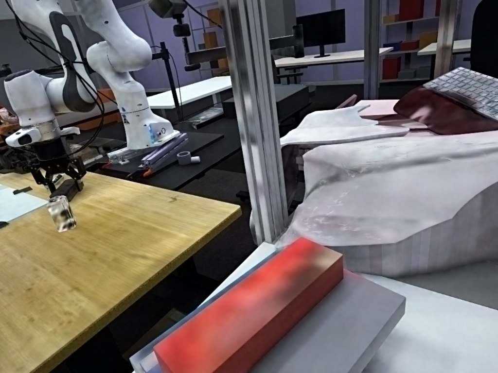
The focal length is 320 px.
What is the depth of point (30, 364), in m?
0.445
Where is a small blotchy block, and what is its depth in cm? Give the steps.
Location: (63, 211)
Edges: (54, 196), (68, 229)
Size in the image = √((68 - 54)² + (229 - 196)²) = 36 px
Actual size ≈ 8.6 cm
Distance = focal length · actual size / size in the image = 320 · 8.6 / 36 = 76.4 cm
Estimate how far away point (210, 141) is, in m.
1.399
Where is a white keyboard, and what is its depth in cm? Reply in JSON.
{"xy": [455, 84], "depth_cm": 81.1}
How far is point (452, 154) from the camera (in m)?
0.563
